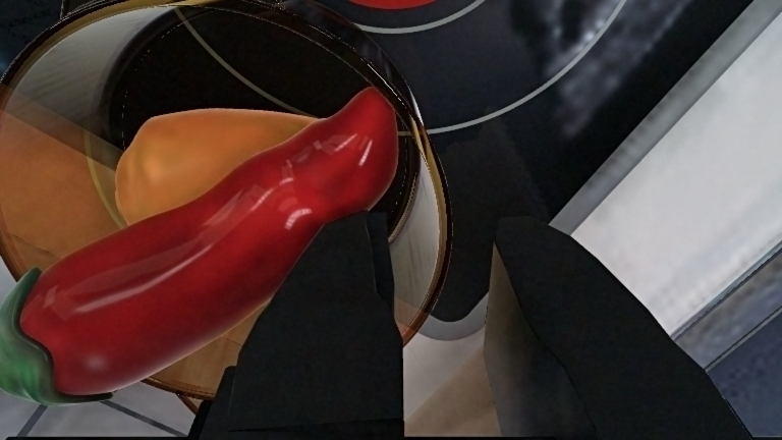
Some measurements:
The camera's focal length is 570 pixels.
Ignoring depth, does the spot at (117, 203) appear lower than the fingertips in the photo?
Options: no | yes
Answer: no
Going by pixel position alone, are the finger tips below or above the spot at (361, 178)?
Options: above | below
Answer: below
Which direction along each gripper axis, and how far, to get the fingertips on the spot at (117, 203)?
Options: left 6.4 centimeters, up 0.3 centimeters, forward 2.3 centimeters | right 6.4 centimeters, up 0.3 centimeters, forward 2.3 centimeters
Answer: left 6.4 centimeters, up 0.3 centimeters, forward 2.3 centimeters
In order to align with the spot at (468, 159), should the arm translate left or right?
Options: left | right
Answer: right
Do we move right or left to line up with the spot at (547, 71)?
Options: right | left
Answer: right
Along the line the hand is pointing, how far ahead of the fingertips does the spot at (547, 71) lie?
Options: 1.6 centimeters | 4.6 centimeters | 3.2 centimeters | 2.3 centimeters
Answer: 4.6 centimeters
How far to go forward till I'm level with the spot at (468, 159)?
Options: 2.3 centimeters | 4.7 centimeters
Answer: 4.7 centimeters
